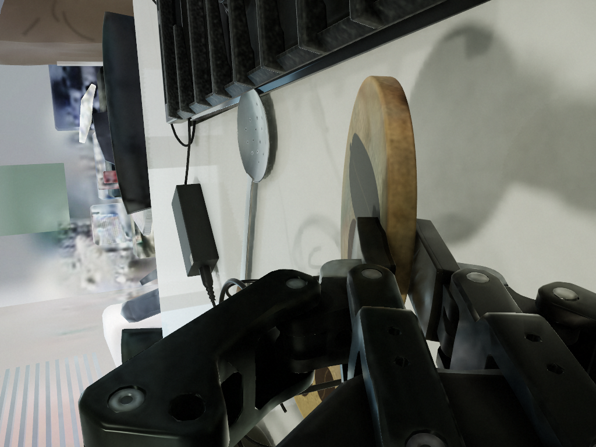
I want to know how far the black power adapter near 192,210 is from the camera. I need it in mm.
~649 mm
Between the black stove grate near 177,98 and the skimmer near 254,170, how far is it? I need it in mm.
~211 mm
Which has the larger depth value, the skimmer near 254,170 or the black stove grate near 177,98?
the black stove grate
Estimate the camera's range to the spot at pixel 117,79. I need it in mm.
~1137 mm
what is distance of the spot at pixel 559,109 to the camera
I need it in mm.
~201 mm
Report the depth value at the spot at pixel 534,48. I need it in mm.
~209 mm
